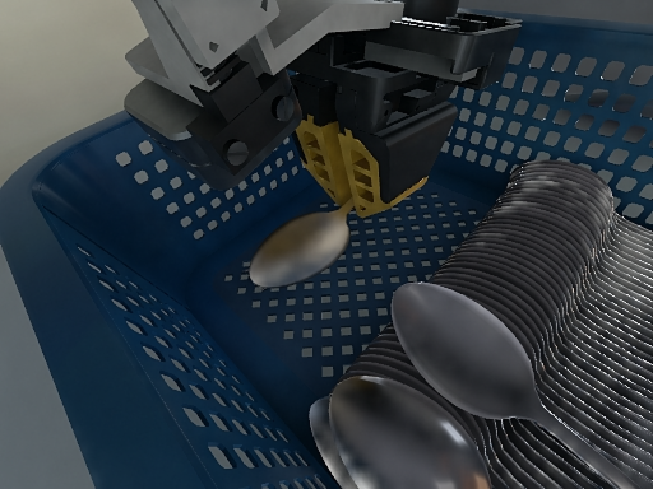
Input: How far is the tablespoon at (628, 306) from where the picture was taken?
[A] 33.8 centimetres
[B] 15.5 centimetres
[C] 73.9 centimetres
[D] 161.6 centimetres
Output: [B] 15.5 centimetres
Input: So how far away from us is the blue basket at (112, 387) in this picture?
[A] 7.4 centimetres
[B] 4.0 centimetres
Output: [A] 7.4 centimetres
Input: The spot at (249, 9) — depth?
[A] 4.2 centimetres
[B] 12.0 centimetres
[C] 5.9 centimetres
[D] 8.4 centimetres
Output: [C] 5.9 centimetres
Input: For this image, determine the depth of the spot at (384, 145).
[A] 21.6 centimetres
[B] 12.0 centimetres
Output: [B] 12.0 centimetres
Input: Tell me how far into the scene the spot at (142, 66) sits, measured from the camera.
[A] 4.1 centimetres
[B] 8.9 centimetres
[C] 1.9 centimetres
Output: [B] 8.9 centimetres
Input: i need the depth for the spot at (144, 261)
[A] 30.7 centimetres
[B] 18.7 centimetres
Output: [B] 18.7 centimetres
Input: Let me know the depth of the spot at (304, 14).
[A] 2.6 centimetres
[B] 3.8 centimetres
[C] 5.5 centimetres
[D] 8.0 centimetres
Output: [D] 8.0 centimetres
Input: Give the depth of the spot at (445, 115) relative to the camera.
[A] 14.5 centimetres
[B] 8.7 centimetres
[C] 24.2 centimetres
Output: [A] 14.5 centimetres
